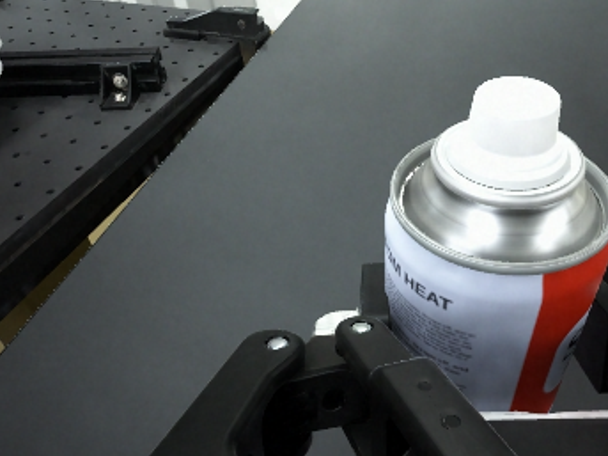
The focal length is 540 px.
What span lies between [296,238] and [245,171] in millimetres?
86

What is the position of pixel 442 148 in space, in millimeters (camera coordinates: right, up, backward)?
(30, 18, -118)

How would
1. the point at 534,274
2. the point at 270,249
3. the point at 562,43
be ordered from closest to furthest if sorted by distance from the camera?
the point at 534,274
the point at 270,249
the point at 562,43

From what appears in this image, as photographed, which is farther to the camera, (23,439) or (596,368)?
(23,439)

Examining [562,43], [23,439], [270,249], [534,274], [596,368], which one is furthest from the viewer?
[562,43]

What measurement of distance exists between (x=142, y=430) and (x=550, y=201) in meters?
0.225

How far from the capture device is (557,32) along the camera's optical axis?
1.816ft

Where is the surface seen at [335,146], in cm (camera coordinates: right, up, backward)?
(2.5, 6.4, -42.7)

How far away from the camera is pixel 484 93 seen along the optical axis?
0.107m

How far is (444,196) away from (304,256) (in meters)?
0.228

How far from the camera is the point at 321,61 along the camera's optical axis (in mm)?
539

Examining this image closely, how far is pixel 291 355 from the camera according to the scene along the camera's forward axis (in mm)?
113

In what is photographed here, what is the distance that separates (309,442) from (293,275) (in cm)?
20.6

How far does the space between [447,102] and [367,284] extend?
35.6cm

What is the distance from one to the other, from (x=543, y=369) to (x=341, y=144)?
0.319 m

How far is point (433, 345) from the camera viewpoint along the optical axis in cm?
12.7

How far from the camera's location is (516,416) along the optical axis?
0.094 metres

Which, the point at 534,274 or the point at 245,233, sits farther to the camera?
the point at 245,233

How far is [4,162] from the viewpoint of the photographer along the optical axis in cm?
43.6

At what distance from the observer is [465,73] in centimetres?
50.1

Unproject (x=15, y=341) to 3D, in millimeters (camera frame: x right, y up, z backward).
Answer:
(-157, -62, -308)

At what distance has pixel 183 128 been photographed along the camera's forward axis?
514mm

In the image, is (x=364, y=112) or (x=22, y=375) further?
(x=364, y=112)
